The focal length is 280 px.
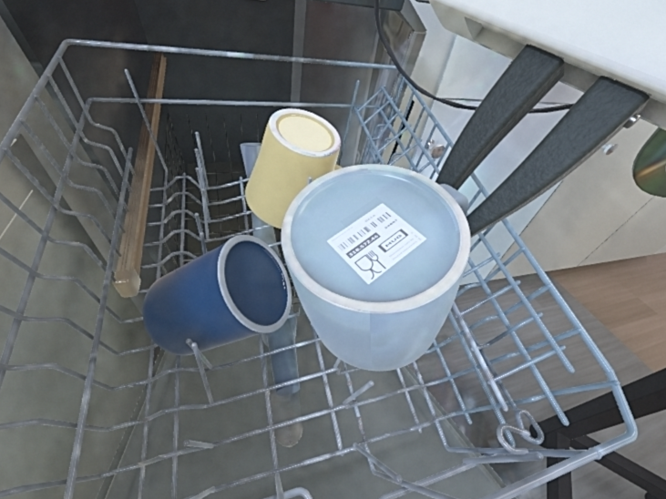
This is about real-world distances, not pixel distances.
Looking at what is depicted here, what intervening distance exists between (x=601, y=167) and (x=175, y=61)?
1.152 m

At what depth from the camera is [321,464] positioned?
0.336 meters

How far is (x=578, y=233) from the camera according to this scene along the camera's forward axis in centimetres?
97.3

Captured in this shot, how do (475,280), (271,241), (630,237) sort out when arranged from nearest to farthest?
1. (271,241)
2. (475,280)
3. (630,237)

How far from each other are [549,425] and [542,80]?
3.013ft

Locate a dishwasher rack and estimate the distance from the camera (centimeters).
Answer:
(280, 384), 26.2 centimeters

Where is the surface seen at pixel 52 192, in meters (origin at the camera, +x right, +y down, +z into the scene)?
(-0.421, -0.085, 0.417)

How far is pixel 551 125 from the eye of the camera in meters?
0.605

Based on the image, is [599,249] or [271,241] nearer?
[271,241]

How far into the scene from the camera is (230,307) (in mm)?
194

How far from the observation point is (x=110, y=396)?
0.489 m

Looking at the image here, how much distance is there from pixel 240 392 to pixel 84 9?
583mm

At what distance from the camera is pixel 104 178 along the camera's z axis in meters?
0.375

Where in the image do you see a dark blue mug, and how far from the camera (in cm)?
(186, 300), 21.0 cm

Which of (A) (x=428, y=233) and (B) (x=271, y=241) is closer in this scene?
(A) (x=428, y=233)

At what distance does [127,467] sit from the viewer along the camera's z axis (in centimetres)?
22.0

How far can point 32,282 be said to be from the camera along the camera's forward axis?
0.634 feet

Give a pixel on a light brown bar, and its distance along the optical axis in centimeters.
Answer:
(128, 267), 28.8 centimeters

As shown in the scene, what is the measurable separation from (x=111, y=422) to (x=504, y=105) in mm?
688

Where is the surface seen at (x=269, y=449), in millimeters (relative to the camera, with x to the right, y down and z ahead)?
(-81, 255, 355)
